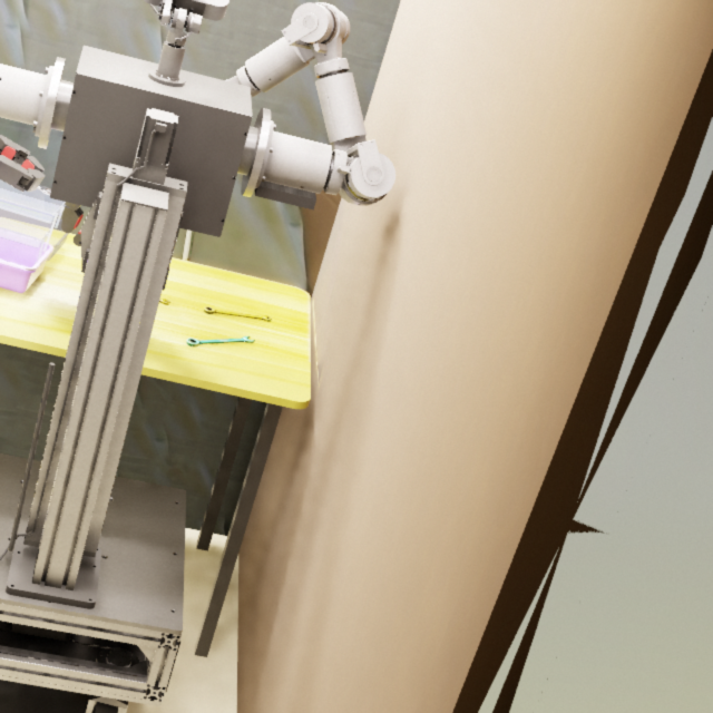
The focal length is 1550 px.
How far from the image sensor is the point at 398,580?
2.259m

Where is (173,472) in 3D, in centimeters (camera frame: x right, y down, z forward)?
(-47.0, 29.9, 397.9)

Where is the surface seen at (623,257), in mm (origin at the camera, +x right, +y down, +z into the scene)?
(278, -103, 1619)

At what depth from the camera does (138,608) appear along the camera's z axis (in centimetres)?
298.9

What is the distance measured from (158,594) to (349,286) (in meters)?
0.753

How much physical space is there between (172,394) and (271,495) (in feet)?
1.297

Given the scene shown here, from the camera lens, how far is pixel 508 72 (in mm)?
2307

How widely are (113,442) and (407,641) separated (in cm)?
96.8

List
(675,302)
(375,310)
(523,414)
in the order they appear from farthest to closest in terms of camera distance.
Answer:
(375,310), (523,414), (675,302)

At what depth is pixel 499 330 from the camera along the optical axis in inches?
79.87

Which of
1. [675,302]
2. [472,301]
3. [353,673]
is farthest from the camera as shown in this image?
[353,673]

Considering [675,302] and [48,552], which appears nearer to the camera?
[675,302]

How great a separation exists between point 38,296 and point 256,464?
59.0 centimetres

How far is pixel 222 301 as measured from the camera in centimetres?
356.2

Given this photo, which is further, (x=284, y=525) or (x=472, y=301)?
(x=284, y=525)

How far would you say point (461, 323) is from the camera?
2.238 m

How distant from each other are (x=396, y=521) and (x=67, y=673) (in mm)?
950

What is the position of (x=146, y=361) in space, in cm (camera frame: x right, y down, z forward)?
(-43.2, 1.0, 319.1)

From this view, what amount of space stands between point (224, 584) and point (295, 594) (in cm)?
48.3

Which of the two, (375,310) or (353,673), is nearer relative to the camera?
(353,673)

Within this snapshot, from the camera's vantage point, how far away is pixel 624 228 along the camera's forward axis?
5.368ft

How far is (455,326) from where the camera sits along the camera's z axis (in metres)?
2.273

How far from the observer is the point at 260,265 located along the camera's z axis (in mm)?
3738
